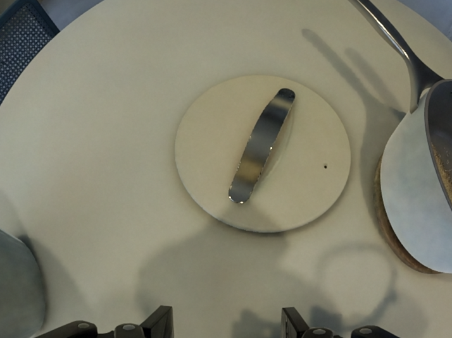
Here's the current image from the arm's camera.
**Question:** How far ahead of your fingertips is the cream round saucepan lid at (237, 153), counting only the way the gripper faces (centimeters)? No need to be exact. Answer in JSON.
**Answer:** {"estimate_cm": 12}

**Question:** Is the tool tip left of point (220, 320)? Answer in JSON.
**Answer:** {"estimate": false}

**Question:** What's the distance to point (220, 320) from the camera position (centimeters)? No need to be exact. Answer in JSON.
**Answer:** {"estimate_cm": 23}

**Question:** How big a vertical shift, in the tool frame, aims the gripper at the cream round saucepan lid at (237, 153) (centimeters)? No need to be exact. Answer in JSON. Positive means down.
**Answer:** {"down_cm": -13}

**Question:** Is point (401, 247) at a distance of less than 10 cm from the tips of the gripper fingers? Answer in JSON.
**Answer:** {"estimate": false}

